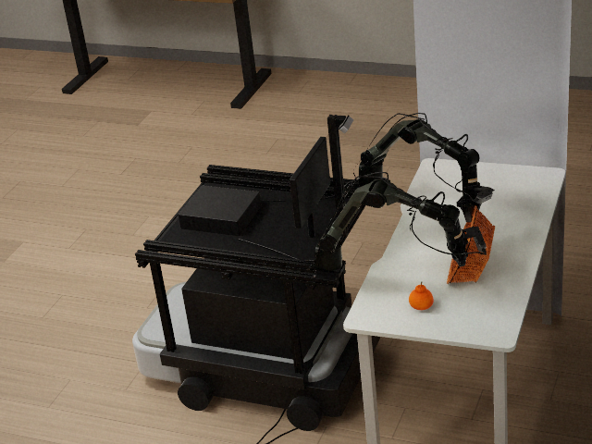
Operator: need distance pixel (x=383, y=398) to the orange at (x=415, y=301)
Robot: 0.91 m
Operator: How far does pixel (x=458, y=256) sit from pixel (x=523, y=38)?
Robot: 1.04 m
Operator: Is pixel (x=458, y=256) more distant from the camera than 2 m?
Robot: Yes
Operator: I want to know how far pixel (x=174, y=391) is from pixel (x=564, y=297).
Robot: 1.80 m
Operator: Ranking pixel (x=564, y=297) and the orange at (x=415, y=301) by distance from the camera, which comes out farther?
Robot: Pixel (x=564, y=297)
Operator: dist pixel (x=394, y=347) to pixel (x=150, y=383)?
Robot: 1.07 m
Operator: How far away does pixel (x=523, y=38) sit from the point where this was shot?
Robot: 4.70 m
Operator: How far back from the lens is pixel (x=394, y=347)?
Robot: 5.27 m
